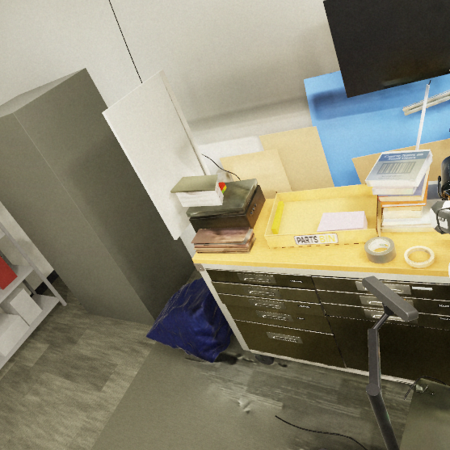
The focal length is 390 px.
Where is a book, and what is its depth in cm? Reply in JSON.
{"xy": [388, 174], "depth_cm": 163.4}
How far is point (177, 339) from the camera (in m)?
2.696
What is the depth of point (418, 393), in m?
1.328
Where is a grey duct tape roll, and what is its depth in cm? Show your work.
Pixel: (374, 244)
Edges: (377, 236), (382, 263)
Size in pixels = sqrt((382 - 377)^2 + (263 - 236)^2) = 27 px
Actual size: about 11.6 cm
Distance = focal length * actual size / size in pixels = 390 * 11.6 / 27 = 167.6 cm
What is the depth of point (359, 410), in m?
2.067
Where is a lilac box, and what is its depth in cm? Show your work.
Pixel: (361, 222)
Edges: (320, 222), (366, 220)
Size in pixels = sqrt((366 - 320)^2 + (222 - 220)^2) = 46 px
Actual size: about 19.6 cm
Distance = focal length * actual size / size in pixels = 390 * 19.6 / 46 = 166.2 cm
